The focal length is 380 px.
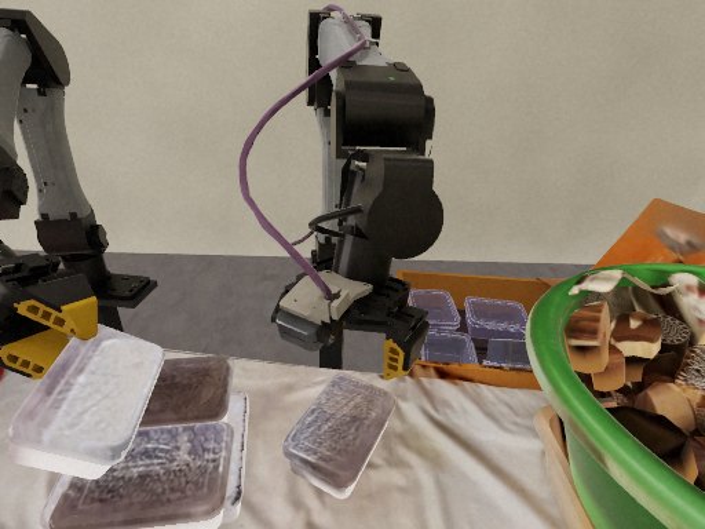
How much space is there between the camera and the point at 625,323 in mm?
386

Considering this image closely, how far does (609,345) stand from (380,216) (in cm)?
29.0

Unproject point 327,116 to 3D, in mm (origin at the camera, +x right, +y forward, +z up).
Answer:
(-36, 536, 206)

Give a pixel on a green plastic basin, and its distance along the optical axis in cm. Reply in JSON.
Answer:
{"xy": [625, 473], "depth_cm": 21.6}

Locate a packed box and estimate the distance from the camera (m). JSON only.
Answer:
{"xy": [331, 436], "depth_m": 0.435}

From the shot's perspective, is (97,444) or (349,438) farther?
(349,438)

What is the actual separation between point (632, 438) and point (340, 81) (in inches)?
12.85

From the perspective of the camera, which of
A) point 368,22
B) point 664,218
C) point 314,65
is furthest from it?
point 664,218

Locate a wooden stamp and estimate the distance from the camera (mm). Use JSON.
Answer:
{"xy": [640, 329], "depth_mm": 374}

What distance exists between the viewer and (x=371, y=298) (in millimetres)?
349

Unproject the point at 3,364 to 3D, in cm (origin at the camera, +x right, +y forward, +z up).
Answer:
(-33.7, 37.1, -9.6)

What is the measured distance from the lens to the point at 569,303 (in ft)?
1.272

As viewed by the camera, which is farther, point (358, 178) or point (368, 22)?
point (368, 22)

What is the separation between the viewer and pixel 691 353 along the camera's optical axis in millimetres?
366

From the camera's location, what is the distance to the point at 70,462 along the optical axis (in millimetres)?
303

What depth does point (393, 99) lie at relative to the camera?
31.0cm

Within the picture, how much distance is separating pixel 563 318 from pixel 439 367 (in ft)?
0.772

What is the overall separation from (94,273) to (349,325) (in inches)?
18.45

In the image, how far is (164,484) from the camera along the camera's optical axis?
0.332 meters

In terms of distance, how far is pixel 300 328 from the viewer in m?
0.310
